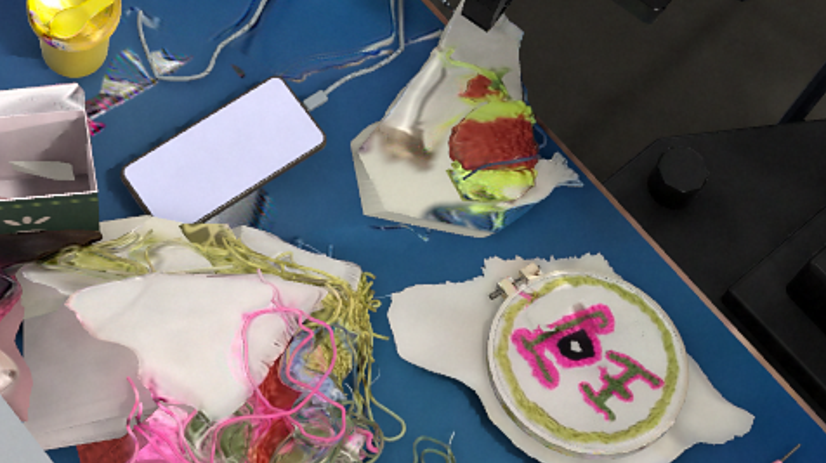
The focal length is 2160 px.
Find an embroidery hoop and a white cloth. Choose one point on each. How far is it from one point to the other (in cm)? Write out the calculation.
Embroidery hoop: pixel (594, 389), depth ≈ 164.7 cm
White cloth: pixel (177, 352), depth ≈ 158.3 cm
Gap in the image plane ≈ 32.0 cm
Depth gap = 164.7 − 158.3 = 6.4 cm
Total distance = √(gap in the image plane² + depth gap²) = √(32.0² + 6.4²) = 32.6 cm
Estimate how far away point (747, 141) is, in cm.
227.0
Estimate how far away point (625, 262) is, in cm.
172.7
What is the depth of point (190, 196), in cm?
169.8
